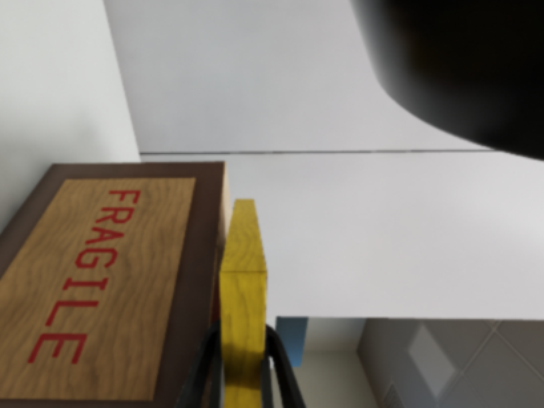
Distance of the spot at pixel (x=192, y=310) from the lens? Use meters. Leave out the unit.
0.135

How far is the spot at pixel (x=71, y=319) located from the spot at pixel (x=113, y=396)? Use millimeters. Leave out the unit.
52

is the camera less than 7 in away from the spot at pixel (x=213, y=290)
yes

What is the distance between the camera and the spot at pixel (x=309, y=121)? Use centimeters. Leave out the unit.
40.0

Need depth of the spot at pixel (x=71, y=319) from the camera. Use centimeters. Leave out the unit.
12.6

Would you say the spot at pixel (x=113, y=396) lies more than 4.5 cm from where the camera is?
yes

